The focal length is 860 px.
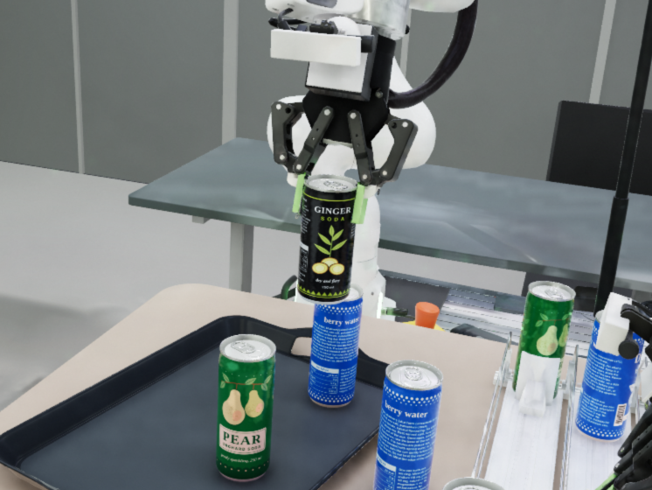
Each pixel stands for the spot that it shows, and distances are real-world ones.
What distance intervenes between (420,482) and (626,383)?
256mm

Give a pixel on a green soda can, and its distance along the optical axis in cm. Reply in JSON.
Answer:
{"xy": [238, 387], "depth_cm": 77.7}

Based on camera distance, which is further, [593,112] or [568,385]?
[593,112]

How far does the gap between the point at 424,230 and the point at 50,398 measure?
0.94 metres

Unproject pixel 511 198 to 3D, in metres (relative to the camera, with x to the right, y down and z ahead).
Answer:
(0.422, -0.106, 1.957)

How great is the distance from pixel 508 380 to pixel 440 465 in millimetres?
199

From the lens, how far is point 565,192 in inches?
79.89

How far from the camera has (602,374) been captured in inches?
34.90

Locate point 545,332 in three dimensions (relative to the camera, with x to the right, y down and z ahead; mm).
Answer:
(241, 96, 945)

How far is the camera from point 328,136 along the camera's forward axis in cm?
80.9

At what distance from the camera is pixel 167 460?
33.05 inches

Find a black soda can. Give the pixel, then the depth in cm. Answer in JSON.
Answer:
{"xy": [334, 210], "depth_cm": 79.2}

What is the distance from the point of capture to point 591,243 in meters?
1.70

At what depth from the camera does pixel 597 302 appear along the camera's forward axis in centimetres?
138.9

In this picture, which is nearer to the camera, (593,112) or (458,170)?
(458,170)

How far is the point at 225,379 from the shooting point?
782mm

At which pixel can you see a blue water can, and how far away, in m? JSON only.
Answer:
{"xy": [336, 360], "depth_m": 0.928}

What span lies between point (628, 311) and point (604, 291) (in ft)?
2.47

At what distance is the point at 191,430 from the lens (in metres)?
0.89

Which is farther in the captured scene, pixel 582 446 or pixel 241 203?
pixel 241 203
